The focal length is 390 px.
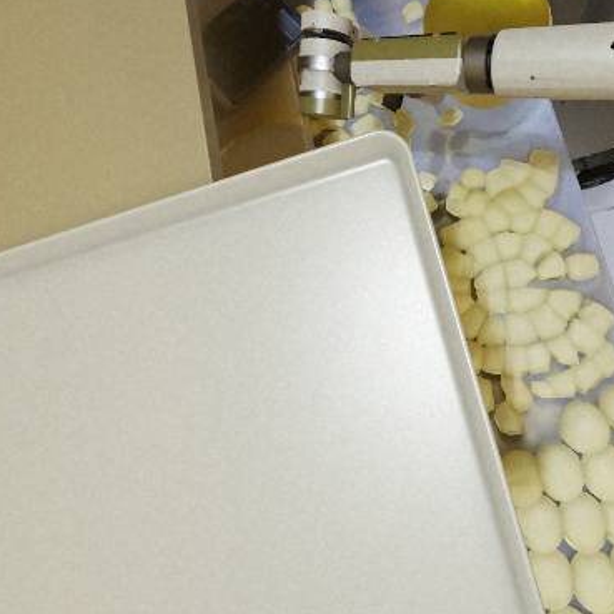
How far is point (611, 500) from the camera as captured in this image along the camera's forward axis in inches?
22.70

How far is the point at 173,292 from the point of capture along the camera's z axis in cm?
33.4

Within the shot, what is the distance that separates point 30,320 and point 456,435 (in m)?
0.33

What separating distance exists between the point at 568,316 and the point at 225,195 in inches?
23.40

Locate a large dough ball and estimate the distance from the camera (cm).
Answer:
(613, 481), 56.5 cm

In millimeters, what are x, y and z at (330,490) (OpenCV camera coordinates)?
(27, 108, 289)

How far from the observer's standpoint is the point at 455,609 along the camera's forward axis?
258 millimetres

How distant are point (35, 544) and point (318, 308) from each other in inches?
9.89

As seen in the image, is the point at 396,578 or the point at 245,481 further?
the point at 245,481

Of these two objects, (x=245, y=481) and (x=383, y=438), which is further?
(x=245, y=481)

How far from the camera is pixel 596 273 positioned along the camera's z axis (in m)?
0.56

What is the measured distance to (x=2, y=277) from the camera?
1.296ft

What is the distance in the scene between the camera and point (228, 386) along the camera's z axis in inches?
12.50

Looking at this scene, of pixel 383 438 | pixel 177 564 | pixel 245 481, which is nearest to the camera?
pixel 383 438

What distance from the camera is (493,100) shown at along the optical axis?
58.9 cm

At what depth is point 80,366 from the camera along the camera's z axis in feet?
1.21

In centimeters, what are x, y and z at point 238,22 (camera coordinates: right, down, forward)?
(-9.8, -45.0, 57.8)

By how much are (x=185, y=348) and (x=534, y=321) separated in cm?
55.4
